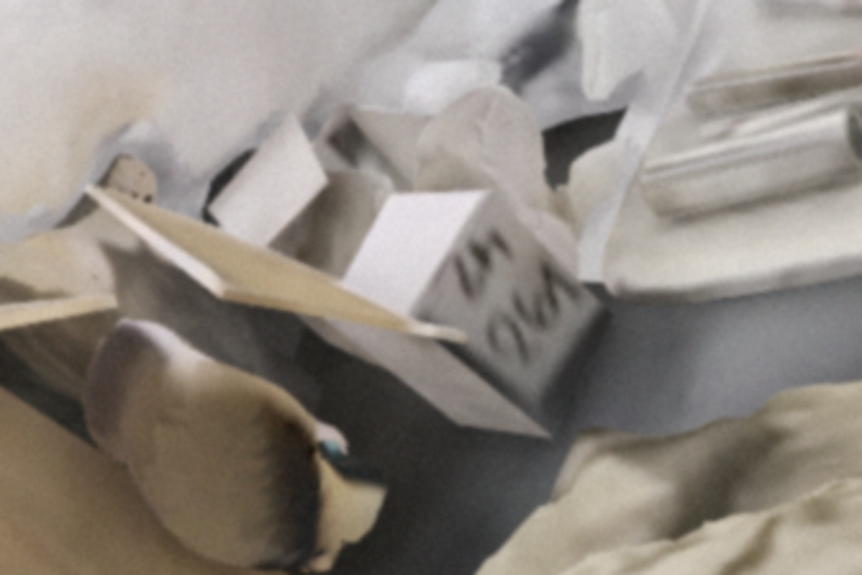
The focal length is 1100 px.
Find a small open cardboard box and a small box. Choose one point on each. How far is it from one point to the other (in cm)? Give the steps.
Small open cardboard box: pixel (265, 273), depth ~ 23.0 cm
Small box: pixel (470, 245), depth ~ 24.1 cm
Gap in the image plane ~ 4.5 cm
Depth gap = 24.1 - 23.0 = 1.1 cm
Distance = sqrt(gap in the image plane**2 + depth gap**2) = sqrt(4.5**2 + 1.1**2) = 4.6 cm
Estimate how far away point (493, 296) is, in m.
0.245
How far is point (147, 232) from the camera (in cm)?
23.5
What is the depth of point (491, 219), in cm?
24.4
